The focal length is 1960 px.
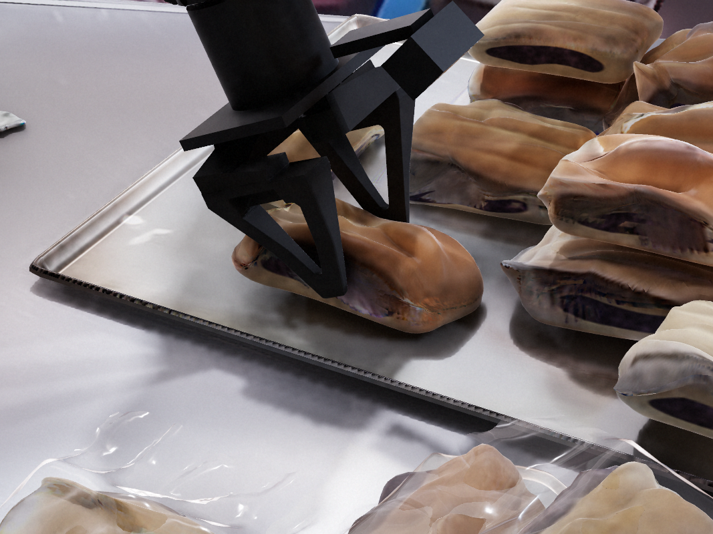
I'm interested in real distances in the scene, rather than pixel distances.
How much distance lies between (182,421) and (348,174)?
172mm

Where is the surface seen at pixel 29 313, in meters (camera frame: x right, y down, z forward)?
(-0.166, 0.024, 1.001)

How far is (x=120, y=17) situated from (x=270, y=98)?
0.38m

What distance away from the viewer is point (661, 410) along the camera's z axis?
86.0 cm

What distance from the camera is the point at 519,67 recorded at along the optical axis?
1108 mm

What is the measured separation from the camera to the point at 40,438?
35.96 inches

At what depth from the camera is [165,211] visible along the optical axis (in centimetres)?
107.7

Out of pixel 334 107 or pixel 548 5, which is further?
pixel 548 5

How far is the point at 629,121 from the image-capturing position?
1.01 metres

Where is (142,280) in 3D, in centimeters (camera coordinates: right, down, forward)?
(-11.1, 0.7, 102.0)

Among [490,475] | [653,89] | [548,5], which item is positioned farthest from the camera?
[548,5]

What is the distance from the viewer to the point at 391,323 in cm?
96.3

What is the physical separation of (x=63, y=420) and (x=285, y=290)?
0.14 metres

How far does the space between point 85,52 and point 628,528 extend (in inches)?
23.63

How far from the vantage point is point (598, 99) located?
1.10m

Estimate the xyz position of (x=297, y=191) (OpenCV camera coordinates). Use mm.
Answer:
(-28, -35, 916)

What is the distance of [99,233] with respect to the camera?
1057 mm

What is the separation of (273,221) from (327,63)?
3.22 inches

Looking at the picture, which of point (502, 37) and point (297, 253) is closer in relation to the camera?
point (297, 253)

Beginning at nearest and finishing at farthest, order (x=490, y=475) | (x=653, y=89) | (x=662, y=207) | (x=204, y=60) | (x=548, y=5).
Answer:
(x=490, y=475) → (x=662, y=207) → (x=653, y=89) → (x=548, y=5) → (x=204, y=60)

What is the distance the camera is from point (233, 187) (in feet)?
3.06

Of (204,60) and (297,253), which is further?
(204,60)

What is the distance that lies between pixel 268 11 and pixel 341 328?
16.4cm
